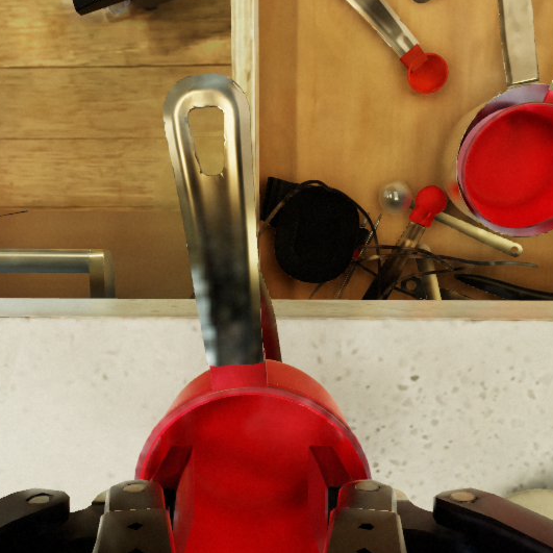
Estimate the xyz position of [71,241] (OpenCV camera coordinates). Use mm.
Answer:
(-221, -38, 587)

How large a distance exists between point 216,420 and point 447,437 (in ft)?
0.394

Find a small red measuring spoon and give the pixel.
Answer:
(421, 215)

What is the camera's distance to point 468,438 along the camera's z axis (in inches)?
9.62

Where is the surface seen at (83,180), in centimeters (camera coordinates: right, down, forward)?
(-39.5, -19.6, 111.8)

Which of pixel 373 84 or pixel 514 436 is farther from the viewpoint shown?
pixel 373 84

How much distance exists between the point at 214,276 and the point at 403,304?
14.9cm

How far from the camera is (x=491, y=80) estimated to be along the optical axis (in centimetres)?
36.1

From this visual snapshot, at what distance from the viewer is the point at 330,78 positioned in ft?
1.177

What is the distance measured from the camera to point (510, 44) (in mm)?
318

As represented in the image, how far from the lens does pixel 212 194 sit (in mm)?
127

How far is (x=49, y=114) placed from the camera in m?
1.092

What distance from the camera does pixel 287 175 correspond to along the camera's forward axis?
37.0cm

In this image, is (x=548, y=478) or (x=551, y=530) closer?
(x=551, y=530)

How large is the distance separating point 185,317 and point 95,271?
0.305ft

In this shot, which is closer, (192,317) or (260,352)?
(260,352)

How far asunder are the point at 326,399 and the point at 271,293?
236 mm

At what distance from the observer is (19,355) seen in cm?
23.4
